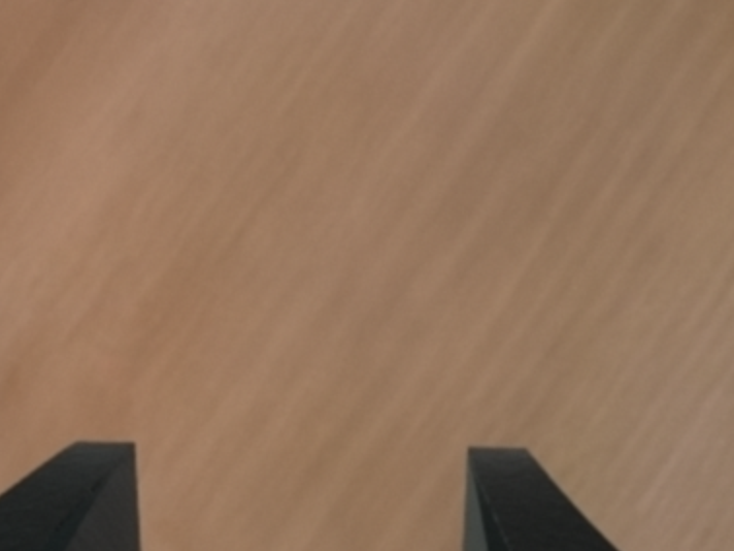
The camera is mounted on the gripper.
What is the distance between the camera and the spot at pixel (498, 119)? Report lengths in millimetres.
Depth: 253 millimetres.

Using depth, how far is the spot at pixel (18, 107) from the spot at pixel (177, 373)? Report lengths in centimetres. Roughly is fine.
Around 6 centimetres, point to point.

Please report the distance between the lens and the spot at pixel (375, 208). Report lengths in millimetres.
Somewhere near 253 millimetres.

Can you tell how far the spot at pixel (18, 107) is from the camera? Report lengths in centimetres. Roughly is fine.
25 centimetres from the camera.

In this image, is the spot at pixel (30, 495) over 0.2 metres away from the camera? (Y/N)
N

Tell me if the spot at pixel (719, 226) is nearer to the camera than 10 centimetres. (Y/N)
N

